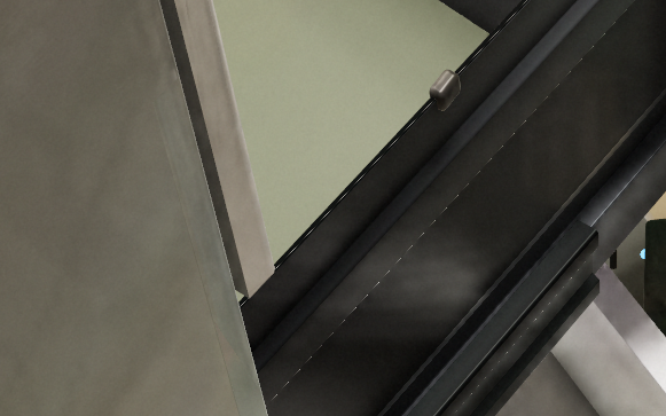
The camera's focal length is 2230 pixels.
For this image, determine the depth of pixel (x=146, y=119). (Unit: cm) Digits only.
65.7
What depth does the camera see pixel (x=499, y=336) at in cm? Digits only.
102.5
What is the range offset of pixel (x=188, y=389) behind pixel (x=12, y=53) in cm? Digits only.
16.4
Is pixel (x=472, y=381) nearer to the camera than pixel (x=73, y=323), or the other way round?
pixel (x=73, y=323)
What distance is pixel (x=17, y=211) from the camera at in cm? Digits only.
62.6
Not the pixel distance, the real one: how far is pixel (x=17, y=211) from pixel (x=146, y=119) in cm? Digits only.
5.3
